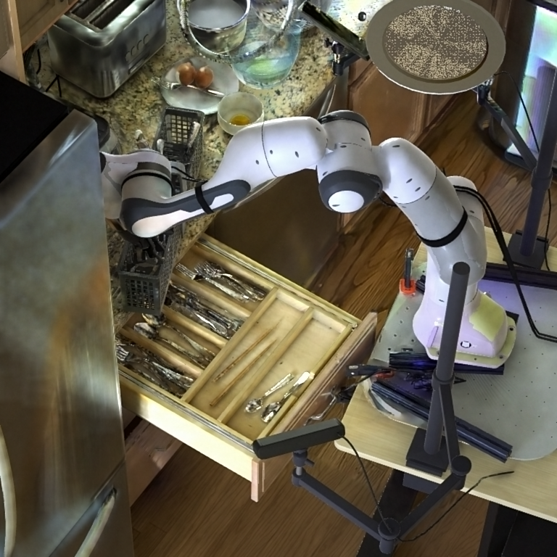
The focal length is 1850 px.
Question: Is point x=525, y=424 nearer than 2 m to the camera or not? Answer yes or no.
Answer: no

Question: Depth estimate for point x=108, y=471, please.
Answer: 3.99 m

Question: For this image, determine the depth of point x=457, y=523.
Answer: 4.76 m

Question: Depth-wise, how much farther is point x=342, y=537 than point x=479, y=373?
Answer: 0.69 m

